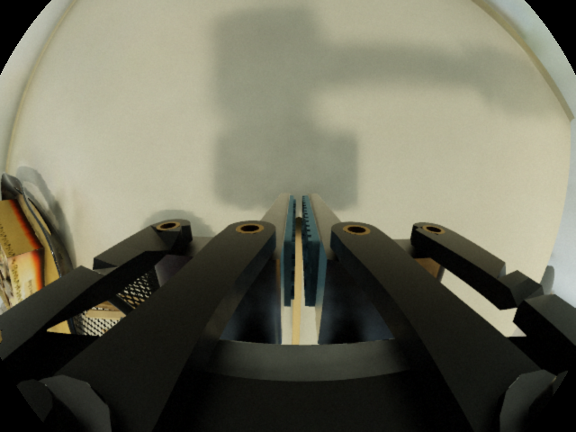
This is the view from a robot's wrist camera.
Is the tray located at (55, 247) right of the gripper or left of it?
Left
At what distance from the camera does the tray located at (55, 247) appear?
~6 inches
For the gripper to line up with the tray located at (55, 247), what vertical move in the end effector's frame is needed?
Down 2 inches
